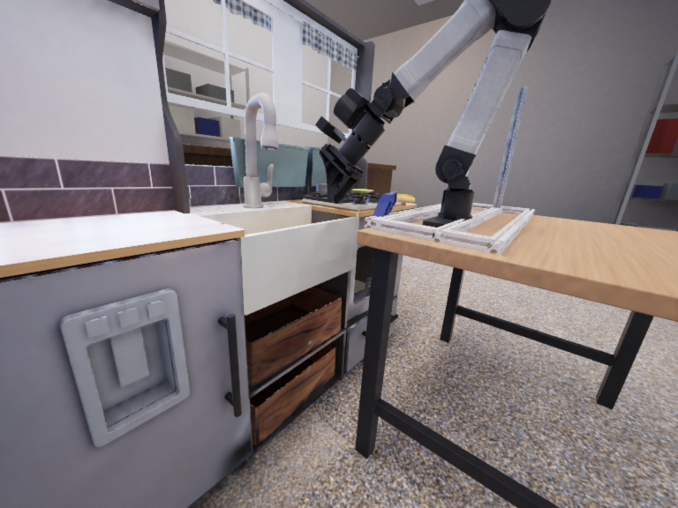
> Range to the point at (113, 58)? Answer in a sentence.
The depth of the point at (113, 58) is 0.455 m.
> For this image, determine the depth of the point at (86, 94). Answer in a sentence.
From where the picture was taken, the point at (86, 94) is about 0.440 m away.
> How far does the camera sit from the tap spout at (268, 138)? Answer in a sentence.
Seen from the camera, the tap spout at (268, 138) lies at a depth of 0.547 m.
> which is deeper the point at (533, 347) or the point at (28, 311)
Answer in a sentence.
Between the point at (533, 347) and the point at (28, 311), the object deeper in the scene is the point at (533, 347).
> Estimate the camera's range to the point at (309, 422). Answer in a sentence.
The point at (309, 422) has a depth from the camera of 0.709 m.
